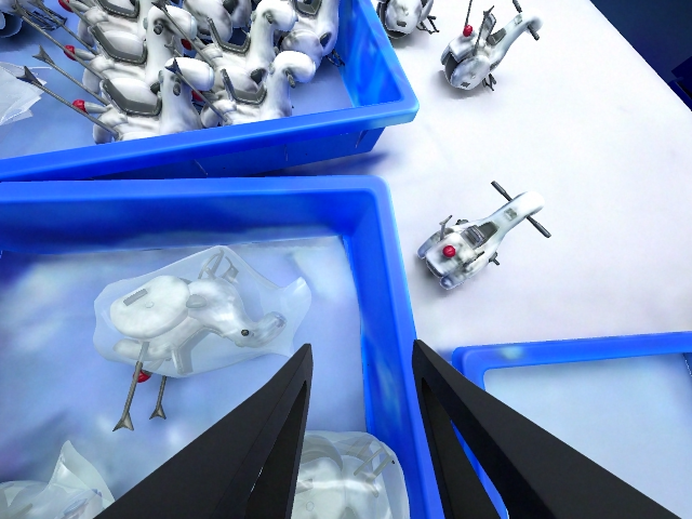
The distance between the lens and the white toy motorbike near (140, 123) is 8 in.
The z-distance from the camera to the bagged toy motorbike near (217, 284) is 7 in.
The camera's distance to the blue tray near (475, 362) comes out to 7 in.
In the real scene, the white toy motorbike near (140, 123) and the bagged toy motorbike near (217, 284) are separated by 7 in, point to point.
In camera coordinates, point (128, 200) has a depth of 7 in.
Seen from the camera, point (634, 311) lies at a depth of 13 in.
